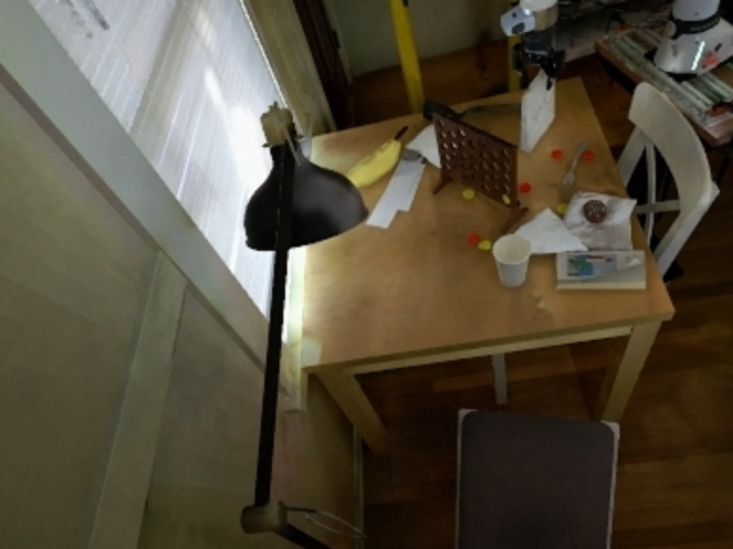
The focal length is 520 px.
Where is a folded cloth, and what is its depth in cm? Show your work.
Location: (594, 236)
Edge pixels: (563, 218), (630, 224)
Apparent size = sqrt((630 - 563)^2 + (224 - 218)^2) = 67 px
Real size ≈ 16.1 cm
Distance = focal length * real size / apparent size = 520 * 16.1 / 67 = 125.0 cm
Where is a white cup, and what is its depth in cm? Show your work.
Location: (509, 248)
Edge pixels: (512, 233), (512, 286)
Apparent size = 286 - 233 = 53 px
Real size ≈ 12.5 cm
Distance = focal length * real size / apparent size = 520 * 12.5 / 53 = 122.6 cm
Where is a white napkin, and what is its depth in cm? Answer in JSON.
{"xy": [552, 238], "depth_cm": 131.1}
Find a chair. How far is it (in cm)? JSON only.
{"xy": [563, 532], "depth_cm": 122.2}
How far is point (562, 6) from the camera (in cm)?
126.9
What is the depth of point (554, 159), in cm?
147.9
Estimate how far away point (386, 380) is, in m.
2.098
